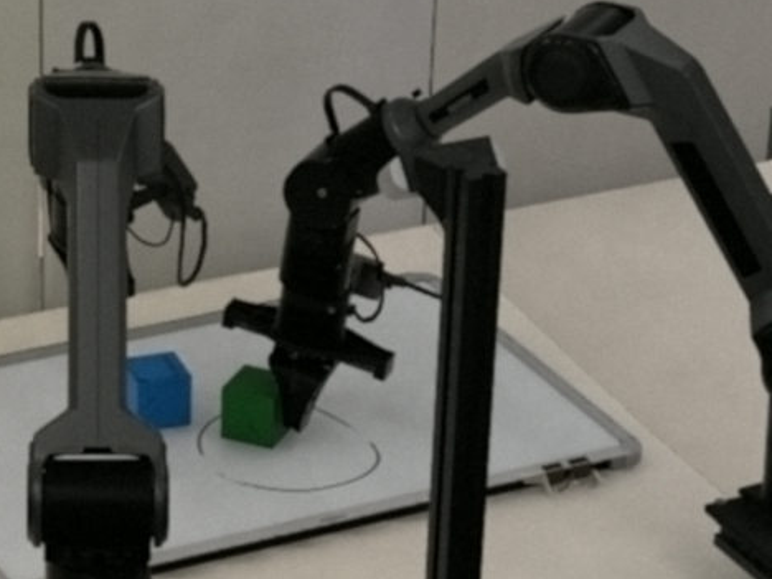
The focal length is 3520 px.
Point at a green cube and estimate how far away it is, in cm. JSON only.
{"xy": [254, 398], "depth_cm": 288.9}
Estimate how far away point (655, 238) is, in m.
3.318
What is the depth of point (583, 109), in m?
2.608
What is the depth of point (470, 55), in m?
3.279
